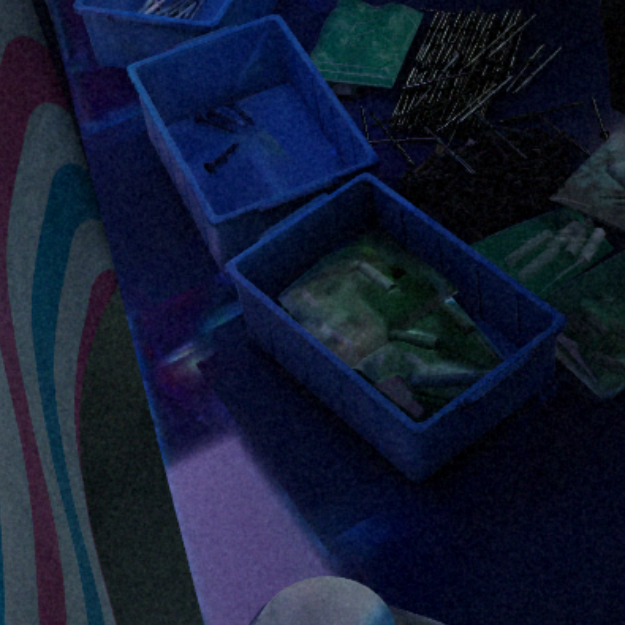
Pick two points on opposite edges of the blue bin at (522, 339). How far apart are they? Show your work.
Physical size ≈ 14.7 cm
Edge pixels: (285, 218), (507, 415)
Size in the image = √((507 - 285)² + (415 - 218)²) = 297 px
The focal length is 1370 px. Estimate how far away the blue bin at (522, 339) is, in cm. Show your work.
Distance from the camera = focal length × physical size / size in the image = 1370 × 14.7 / 297 = 67.8 cm
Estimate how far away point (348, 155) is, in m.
0.74
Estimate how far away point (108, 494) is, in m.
1.56
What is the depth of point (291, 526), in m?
0.62
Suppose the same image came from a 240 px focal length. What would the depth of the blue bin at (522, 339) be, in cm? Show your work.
Distance from the camera = focal length × physical size / size in the image = 240 × 14.7 / 297 = 11.9 cm
